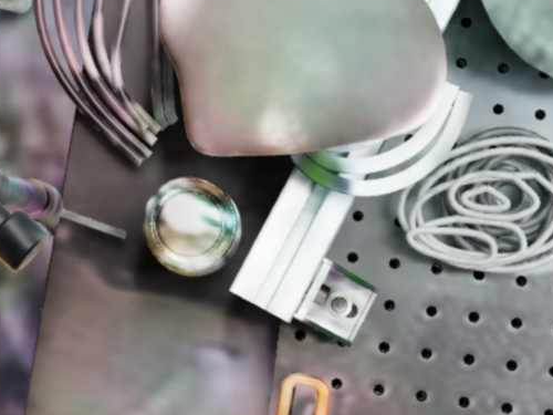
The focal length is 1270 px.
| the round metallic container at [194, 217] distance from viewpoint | 0.731 m |
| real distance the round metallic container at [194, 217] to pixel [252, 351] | 0.105 m |
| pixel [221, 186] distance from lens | 0.794 m |
